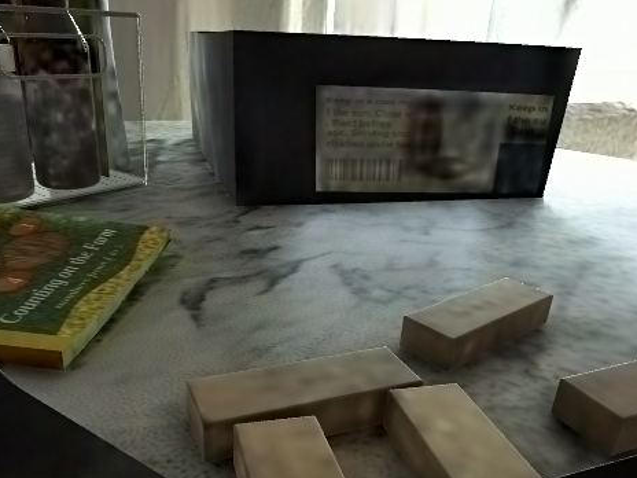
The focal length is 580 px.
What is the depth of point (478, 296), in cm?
25.7
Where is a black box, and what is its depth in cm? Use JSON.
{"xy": [253, 125], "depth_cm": 40.2}
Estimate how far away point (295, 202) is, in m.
0.43
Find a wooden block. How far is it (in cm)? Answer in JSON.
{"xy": [298, 475], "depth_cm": 14.9}
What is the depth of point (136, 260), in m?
0.29
